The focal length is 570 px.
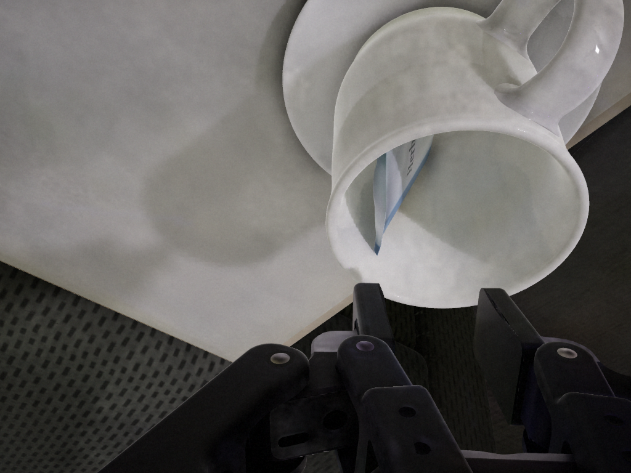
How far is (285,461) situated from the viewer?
12.0cm

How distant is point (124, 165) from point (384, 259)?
0.553 feet

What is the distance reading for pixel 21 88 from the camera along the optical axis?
0.287 m

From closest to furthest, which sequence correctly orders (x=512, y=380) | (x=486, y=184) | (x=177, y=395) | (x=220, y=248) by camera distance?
(x=512, y=380), (x=486, y=184), (x=220, y=248), (x=177, y=395)

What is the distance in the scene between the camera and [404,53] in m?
0.203

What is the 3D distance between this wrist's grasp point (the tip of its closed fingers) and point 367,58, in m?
0.104

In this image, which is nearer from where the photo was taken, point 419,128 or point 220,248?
point 419,128

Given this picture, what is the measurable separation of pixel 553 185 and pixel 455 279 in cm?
5.2

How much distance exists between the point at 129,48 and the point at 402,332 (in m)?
0.575

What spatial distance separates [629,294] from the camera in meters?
1.045

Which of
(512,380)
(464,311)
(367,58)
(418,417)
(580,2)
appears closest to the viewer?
(418,417)

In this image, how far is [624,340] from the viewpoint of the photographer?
1.149 m

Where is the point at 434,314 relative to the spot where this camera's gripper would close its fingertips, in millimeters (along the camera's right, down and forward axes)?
(137, 88, 641)

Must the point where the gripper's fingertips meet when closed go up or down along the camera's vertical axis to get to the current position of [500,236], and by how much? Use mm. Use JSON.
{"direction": "up", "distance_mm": 23}

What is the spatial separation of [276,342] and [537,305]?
0.791 metres

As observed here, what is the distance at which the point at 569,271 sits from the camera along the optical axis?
1.012m

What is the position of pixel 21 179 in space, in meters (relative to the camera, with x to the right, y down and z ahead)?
(-0.171, -0.033, 0.331)

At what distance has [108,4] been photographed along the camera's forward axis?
0.828 ft

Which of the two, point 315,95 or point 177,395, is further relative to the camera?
point 177,395

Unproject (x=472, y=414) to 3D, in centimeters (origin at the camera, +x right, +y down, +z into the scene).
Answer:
(20.2, 23.0, 73.5)

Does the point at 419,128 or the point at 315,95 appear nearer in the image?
the point at 419,128

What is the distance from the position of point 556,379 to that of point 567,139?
7.40 inches

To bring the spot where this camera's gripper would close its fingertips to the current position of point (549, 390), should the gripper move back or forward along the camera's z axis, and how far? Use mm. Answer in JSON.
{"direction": "back", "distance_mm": 59}

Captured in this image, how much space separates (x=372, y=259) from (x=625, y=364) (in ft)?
3.931

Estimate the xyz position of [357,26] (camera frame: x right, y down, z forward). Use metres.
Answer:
(0.018, -0.090, 0.245)

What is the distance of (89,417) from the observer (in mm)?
547

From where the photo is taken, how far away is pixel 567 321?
1114 mm
